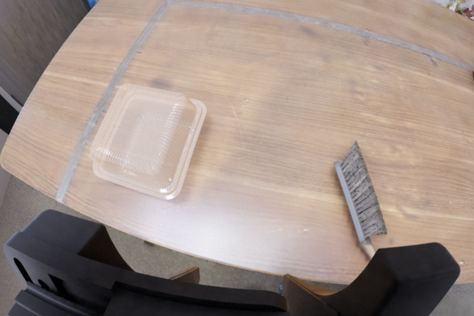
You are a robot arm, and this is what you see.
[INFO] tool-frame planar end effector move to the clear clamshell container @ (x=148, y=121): 11.9 cm left, 5.1 cm up.
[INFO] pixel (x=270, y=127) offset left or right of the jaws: 2.6 cm right.
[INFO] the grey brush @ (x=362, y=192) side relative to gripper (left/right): Right.
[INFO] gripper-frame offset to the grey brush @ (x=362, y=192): 14.1 cm right, 4.4 cm down, 16.1 cm forward.
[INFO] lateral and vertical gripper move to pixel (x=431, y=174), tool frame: 28.8 cm right, 5.4 cm down.
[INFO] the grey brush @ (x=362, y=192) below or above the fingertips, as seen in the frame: Above.
